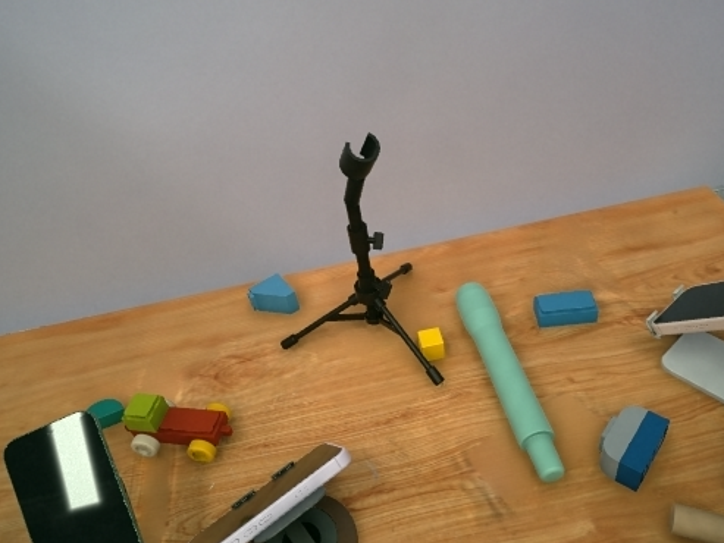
Along the optical axis, the black tripod seen at 366,285 is offset behind the mint green tube seen at 526,413 by 9.2 centimeters.
Along the optical axis, the surface at 649,416 is offset behind the black phone seen at 69,457 by 7.7 centimeters.
Along the optical axis, the surface at 350,333 is offset behind the surface at 478,504 by 17.9 centimeters.
